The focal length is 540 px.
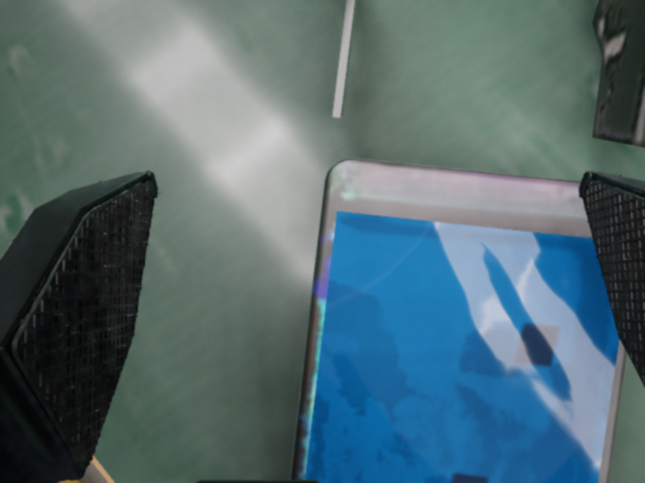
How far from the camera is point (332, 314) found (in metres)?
0.130

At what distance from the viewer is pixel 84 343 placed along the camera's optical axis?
0.243 feet

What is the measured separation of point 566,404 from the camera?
0.420 feet

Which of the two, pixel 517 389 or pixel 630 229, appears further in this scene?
pixel 517 389

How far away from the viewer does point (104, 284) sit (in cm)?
8.1

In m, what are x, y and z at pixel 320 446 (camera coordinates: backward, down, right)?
(-0.132, 0.050, 0.000)

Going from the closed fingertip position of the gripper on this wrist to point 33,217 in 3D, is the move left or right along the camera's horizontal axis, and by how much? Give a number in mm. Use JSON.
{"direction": "left", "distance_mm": 47}

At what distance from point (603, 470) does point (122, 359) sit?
0.378 ft

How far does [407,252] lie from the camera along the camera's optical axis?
12.8cm

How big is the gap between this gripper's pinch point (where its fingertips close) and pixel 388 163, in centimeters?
2.5

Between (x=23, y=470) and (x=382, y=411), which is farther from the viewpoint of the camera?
(x=382, y=411)

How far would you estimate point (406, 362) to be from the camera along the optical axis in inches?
5.08

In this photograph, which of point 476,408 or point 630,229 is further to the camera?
point 476,408

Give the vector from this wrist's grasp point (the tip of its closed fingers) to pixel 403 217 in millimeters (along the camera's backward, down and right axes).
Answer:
(-23, 6, 12)

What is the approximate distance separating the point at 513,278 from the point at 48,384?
3.93 inches

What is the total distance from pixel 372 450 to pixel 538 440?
4.0cm

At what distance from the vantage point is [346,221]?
0.128 meters

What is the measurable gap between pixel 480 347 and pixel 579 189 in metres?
0.044

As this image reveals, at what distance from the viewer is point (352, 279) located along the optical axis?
12.9 centimetres

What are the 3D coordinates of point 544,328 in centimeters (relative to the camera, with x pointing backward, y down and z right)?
(-12.7, 2.1, 5.3)

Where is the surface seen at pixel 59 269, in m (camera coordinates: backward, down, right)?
(-0.068, 0.004, -0.033)

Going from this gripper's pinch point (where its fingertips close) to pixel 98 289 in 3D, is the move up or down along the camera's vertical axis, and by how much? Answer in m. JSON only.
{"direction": "down", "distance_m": 0.019}

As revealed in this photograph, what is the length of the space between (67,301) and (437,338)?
8.6cm

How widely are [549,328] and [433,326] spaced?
0.027 metres

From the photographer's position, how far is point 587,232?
0.127 m
